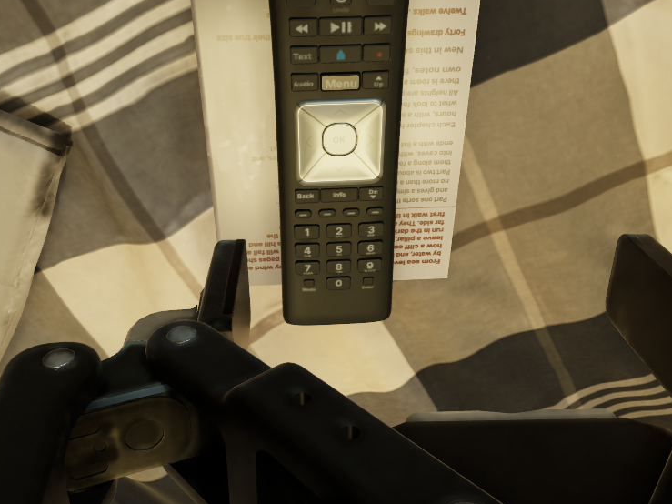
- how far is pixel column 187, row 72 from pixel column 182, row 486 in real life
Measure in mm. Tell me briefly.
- Close to 210 mm.
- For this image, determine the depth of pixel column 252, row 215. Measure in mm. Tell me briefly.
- Maybe 294 mm.
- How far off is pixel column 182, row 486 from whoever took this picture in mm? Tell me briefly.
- Close to 115 mm.
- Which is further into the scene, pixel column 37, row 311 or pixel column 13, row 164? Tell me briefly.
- My answer is pixel column 37, row 311.
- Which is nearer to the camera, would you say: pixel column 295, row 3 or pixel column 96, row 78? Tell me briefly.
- Pixel column 295, row 3, I think.
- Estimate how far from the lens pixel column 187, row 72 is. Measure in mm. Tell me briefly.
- Pixel column 187, row 72 sits about 287 mm away.
